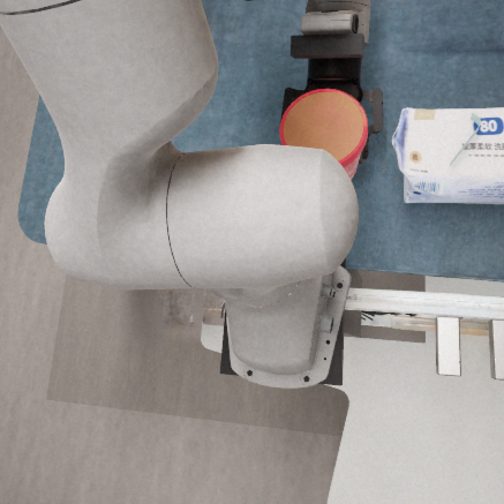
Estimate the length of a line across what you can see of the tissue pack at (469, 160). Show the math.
True size ≈ 12.6 cm
Edges: (469, 108), (469, 204)
Size in the image = 204 - 108 = 96 px
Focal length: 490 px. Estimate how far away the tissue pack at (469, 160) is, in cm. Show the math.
Depth = focal length · true size / size in the image = 490 · 12.6 / 96 = 64.3 cm
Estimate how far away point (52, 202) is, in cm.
38.2
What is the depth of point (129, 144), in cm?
28.2
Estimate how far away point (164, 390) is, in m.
1.50
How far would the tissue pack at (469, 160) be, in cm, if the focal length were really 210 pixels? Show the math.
Depth = focal length · true size / size in the image = 210 · 12.6 / 96 = 27.6 cm
